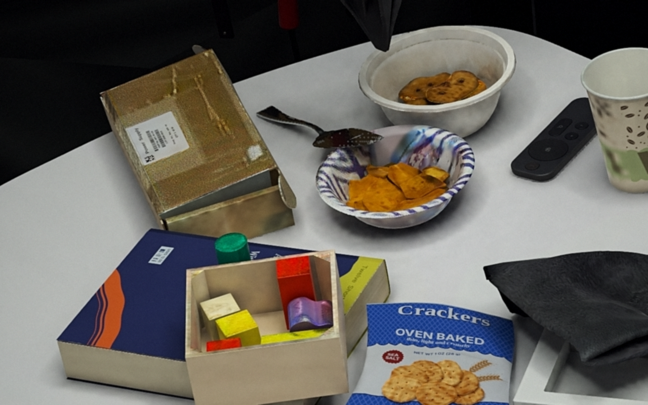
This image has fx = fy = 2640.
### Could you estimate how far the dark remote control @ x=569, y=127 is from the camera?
256 cm

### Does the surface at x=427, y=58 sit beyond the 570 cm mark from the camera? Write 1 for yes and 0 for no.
0

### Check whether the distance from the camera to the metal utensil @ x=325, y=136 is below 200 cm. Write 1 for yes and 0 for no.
0

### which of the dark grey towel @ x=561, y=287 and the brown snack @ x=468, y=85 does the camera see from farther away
the brown snack

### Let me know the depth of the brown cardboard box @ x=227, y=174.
249 cm

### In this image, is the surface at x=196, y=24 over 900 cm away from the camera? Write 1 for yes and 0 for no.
0

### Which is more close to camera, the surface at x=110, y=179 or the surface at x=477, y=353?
the surface at x=477, y=353

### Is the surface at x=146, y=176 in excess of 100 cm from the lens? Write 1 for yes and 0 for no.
1

